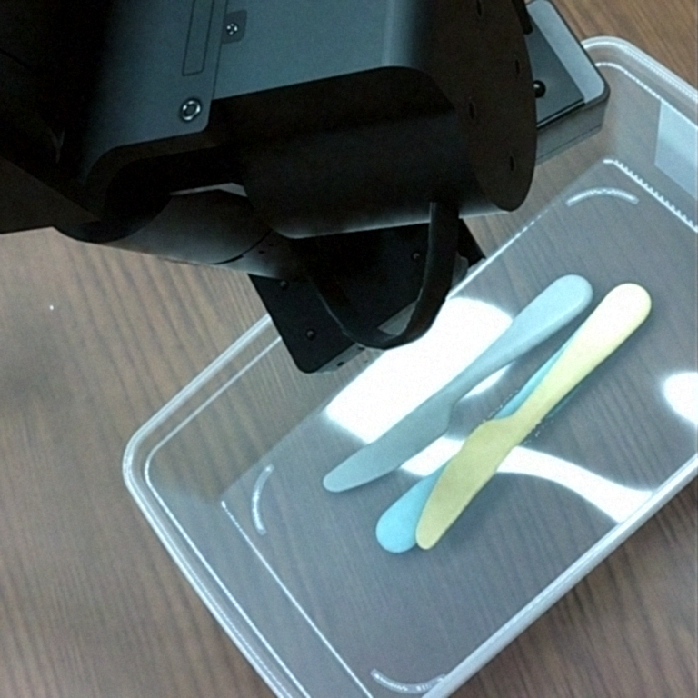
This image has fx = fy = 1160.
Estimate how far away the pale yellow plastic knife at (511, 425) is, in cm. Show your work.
Actual span ≈ 16.7 cm
Edge pixels: (417, 527), (641, 287)
Span in the image = √((641 − 417)² + (527 − 287)²) = 328 px
Distance = focal length × actual span / span in the image = 1160 × 16.7 / 328 = 59.1 cm
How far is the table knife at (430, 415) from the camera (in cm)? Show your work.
Actual span ≈ 16.6 cm
Edge pixels: (343, 490), (588, 282)
Span in the image = √((588 − 343)² + (490 − 282)²) = 321 px
Distance = focal length × actual span / span in the image = 1160 × 16.6 / 321 = 60.0 cm
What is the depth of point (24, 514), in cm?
64.9
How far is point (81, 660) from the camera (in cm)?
61.4
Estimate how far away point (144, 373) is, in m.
0.659
